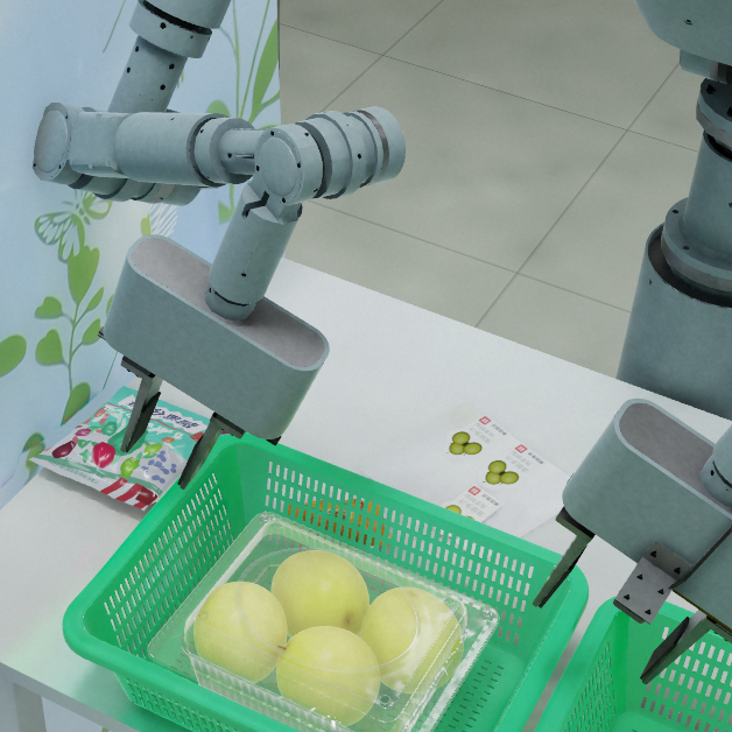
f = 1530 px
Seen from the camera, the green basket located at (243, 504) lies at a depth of 1.33 m.
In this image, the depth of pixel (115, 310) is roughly 1.10 m.
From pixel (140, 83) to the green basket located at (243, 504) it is 0.37 m.
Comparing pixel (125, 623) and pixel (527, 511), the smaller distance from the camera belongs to pixel (125, 623).
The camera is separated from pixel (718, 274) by 1.46 m.
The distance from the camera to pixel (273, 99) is 1.64 m.
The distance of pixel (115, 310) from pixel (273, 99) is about 0.60 m.
